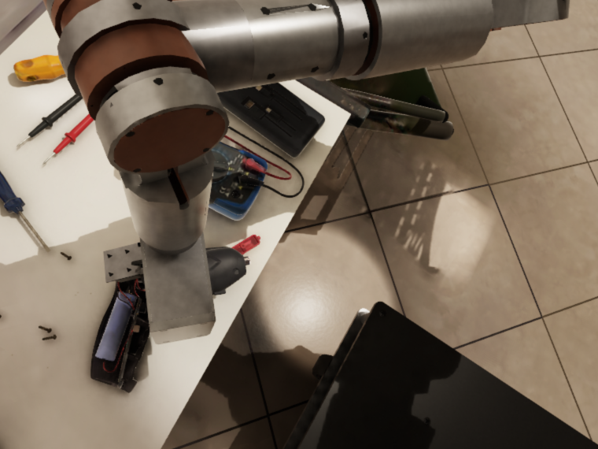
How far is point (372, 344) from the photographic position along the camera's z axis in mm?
828

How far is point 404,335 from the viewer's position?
84.5 centimetres

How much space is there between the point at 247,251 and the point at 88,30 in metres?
0.366

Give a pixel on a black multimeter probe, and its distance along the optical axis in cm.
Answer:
[43,124], 53.5 cm

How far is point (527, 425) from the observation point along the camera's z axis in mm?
843

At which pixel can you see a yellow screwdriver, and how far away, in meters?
[43,66], 0.541 meters

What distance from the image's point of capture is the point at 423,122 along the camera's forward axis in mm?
814

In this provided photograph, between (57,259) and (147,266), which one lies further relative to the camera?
(57,259)

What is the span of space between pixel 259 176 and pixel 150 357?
0.738 ft

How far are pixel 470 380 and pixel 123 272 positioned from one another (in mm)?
679

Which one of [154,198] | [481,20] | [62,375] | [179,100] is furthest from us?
[62,375]

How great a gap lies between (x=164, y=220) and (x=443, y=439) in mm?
727

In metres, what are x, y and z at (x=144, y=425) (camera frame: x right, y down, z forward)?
(-0.151, 0.197, 0.475)

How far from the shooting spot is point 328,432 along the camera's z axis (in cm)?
76.8

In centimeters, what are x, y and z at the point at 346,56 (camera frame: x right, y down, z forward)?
(2.7, -9.4, 26.6)

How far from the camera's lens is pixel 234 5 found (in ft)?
0.770

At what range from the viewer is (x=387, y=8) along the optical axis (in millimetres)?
267

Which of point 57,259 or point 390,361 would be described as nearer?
point 57,259

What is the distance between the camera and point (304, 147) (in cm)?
59.8

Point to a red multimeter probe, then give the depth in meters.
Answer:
(85, 124), 0.546 meters
